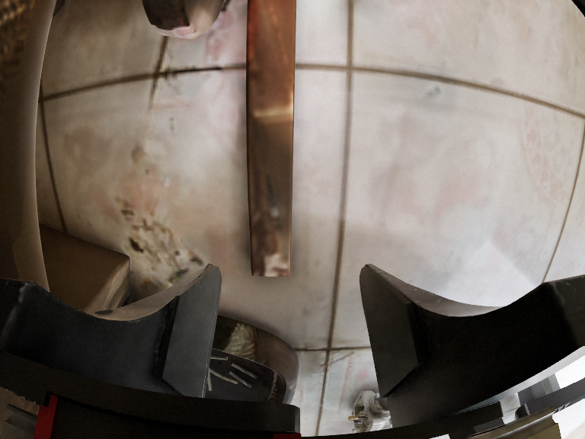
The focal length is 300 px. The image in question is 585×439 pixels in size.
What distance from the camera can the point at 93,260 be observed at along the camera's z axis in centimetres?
25.8

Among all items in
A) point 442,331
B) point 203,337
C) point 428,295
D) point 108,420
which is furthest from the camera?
point 203,337

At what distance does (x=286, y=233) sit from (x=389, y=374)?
0.538 ft

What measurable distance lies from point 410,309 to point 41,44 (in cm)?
19.2

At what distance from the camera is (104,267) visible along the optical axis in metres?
0.256

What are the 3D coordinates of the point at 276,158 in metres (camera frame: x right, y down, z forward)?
(-0.012, -0.047, 0.226)

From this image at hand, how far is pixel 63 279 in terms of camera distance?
219mm

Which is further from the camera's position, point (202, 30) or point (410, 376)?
point (202, 30)

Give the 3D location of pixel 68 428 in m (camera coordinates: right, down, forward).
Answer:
(-0.025, 0.023, 0.021)

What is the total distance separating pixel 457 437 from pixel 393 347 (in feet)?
0.839

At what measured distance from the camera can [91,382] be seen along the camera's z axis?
25mm

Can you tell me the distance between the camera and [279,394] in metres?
0.311

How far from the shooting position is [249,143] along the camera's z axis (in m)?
0.222

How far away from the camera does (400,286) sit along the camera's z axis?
0.103 m

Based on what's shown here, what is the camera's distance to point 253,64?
0.197m

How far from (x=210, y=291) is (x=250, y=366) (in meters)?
0.255

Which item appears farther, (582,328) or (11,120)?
(11,120)
